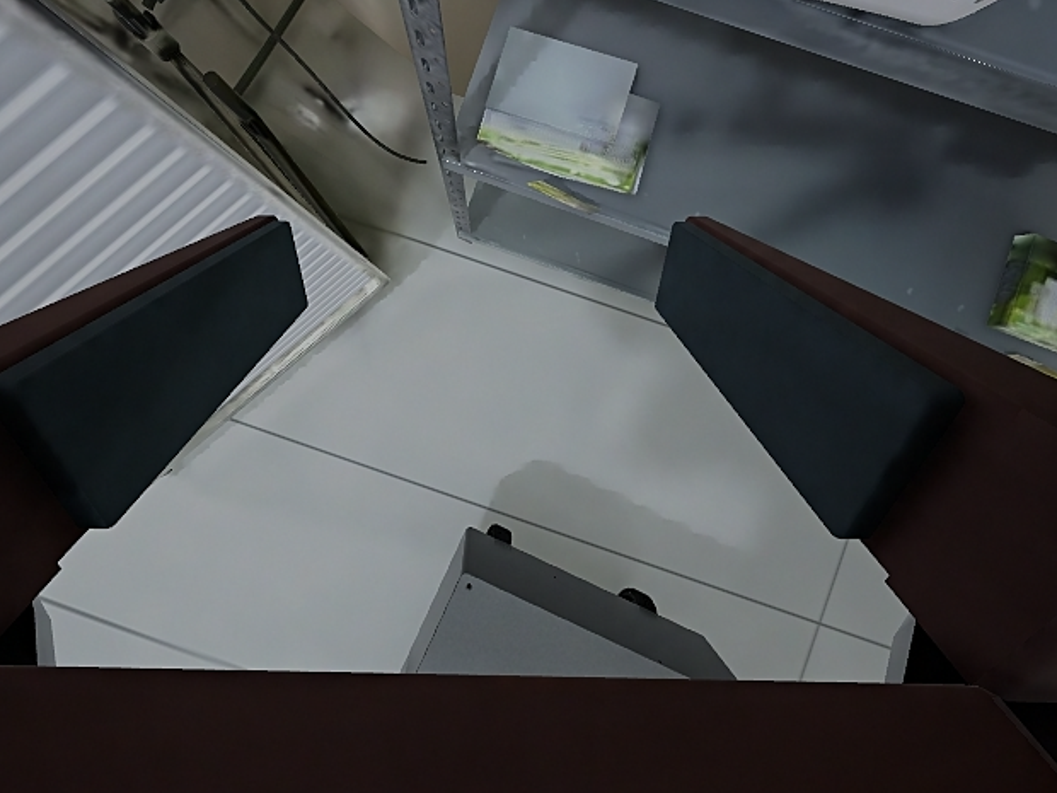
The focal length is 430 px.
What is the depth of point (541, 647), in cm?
71.2
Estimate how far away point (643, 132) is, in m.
0.626
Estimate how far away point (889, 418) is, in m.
0.040
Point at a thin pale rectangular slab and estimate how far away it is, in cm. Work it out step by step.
Pixel: (600, 79)
Edges: (498, 67), (625, 104)
Span in pixels = √((625 - 498)² + (104 - 67)²) = 132 px
Physical span ≈ 19.3 cm
Depth = focal length × physical span / span in pixels = 430 × 19.3 / 132 = 62.9 cm
